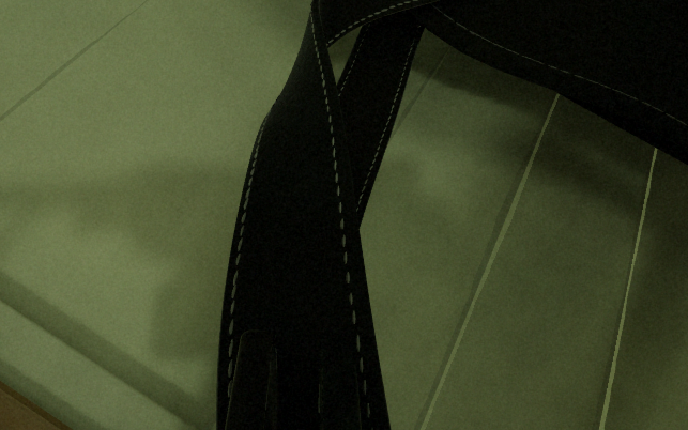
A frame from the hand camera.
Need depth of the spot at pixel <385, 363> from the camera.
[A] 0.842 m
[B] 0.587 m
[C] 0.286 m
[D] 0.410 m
[C]
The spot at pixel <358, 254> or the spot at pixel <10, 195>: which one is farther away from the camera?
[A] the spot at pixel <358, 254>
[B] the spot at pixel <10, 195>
[B]
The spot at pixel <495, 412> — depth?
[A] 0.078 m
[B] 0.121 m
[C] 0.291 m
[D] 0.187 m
[C]
